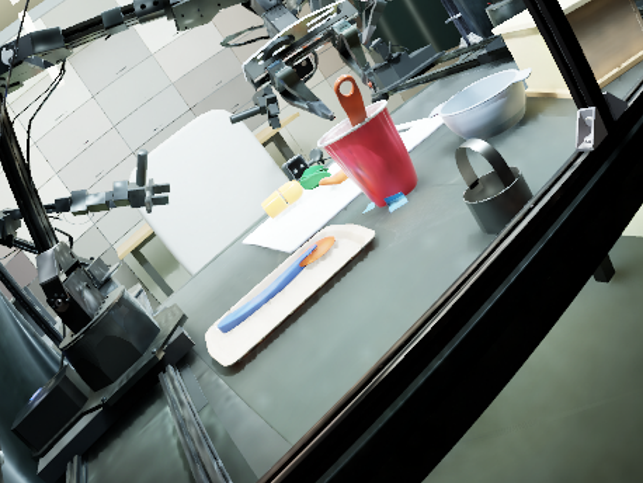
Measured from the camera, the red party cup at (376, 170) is 606 millimeters away.
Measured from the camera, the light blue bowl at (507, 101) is 579 millimeters away.
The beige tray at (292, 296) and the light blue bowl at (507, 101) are 344 millimeters apart.
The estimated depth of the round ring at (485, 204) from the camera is 403 millimeters.
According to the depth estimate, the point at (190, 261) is 1543 millimeters from the camera.
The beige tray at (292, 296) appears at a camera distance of 573 millimeters.
